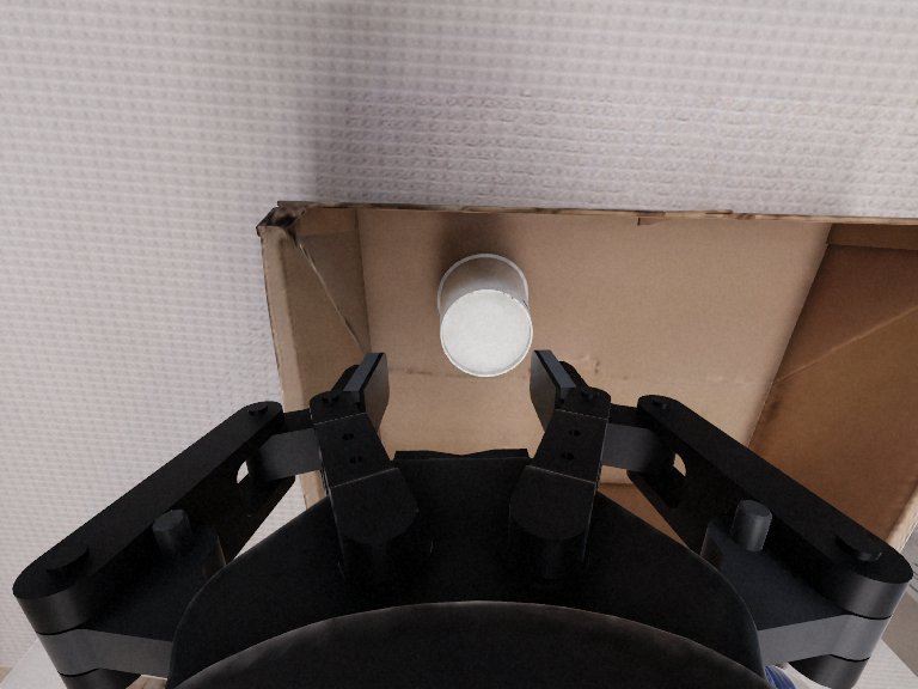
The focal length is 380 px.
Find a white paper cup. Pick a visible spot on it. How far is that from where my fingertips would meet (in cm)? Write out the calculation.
Where the fingertips would meet: pixel (459, 375), depth ≈ 15.4 cm
White paper cup: pixel (478, 296), depth ≈ 21.0 cm
Ahead = object depth - fingertip depth = 21.0 - 15.4 = 5.6 cm
Right of the fingertips ≈ 1.1 cm
Down from the fingertips ≈ -3.9 cm
Distance = √(ahead² + right² + down²) = √(5.6² + 1.1² + (-3.9)²) = 6.9 cm
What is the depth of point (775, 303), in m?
0.288
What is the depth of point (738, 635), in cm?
4.9
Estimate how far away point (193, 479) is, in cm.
7.8
